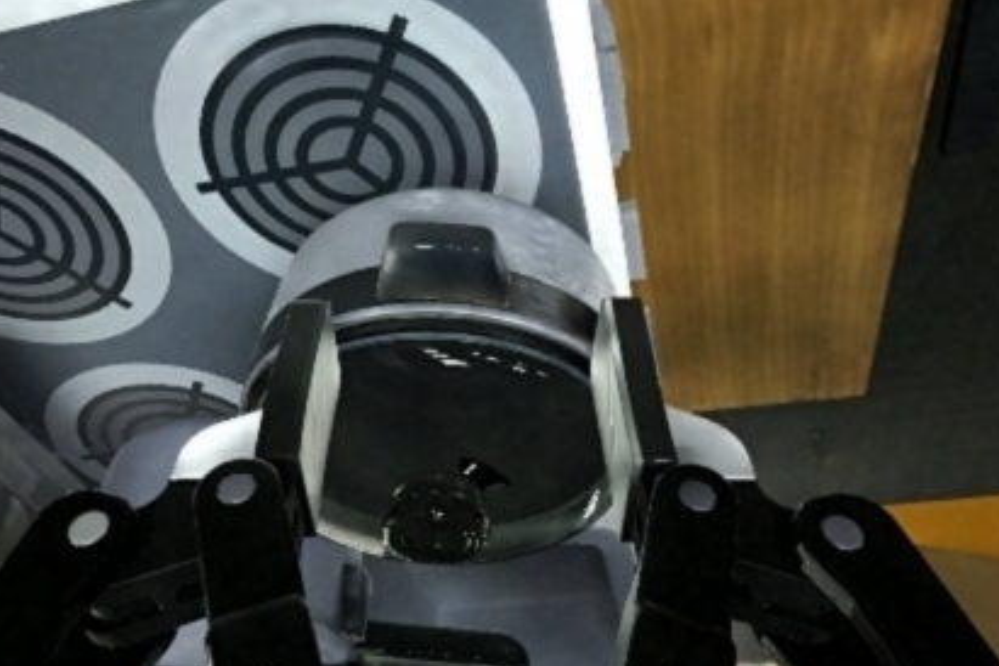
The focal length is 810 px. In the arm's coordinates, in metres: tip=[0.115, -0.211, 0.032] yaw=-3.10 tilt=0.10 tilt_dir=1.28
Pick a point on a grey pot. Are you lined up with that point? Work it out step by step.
Grey pot: pixel (480, 251)
Spot straight below the gripper: (478, 66)
Offset right in the picture ≈ 0.001 m
Offset up in the picture ≈ -0.018 m
Picture right, in the arm's axes = (cos(yaw), sin(yaw)) = (cos(-3.10), sin(-3.10)) = (-0.999, -0.042)
Picture up, in the arm's axes = (-sin(yaw), cos(yaw)) = (0.042, -0.999)
Move = offset right × picture right + offset up × picture up = 0.001 × (-0.999, -0.042) + (-0.018) × (0.042, -0.999) = (-0.002, 0.018) m
Goal = tip + move = (0.115, -0.211) + (-0.002, 0.018) = (0.113, -0.193) m
Length of the move = √((-0.002)² + 0.018²) = 0.018 m
Lined up (within 0.02 m)? 0.018 < 0.02, so yes
